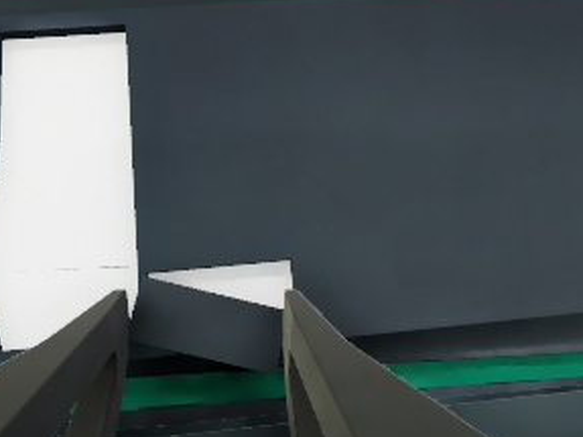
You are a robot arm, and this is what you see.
| nearest pick (the point at <106, 401>, the point at <480, 9>) | point at <106, 401> |
| the dark grey slab at <196, 320> camera range (metres) | 0.128 |
| spatial distance the point at <112, 240> to the point at <480, 9> (metres) | 0.124 |
